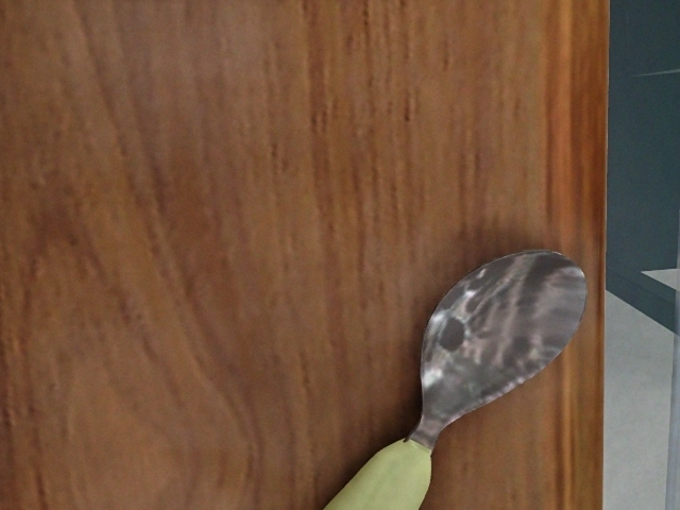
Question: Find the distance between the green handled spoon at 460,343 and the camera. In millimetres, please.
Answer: 137 mm

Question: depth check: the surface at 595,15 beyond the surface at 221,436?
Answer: no

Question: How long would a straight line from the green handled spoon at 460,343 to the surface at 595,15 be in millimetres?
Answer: 77 mm

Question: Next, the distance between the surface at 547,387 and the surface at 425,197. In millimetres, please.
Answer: 56 mm

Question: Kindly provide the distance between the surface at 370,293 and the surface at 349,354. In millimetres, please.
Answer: 16 mm

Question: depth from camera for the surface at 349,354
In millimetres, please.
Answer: 140 mm

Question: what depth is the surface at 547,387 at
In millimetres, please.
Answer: 142 mm

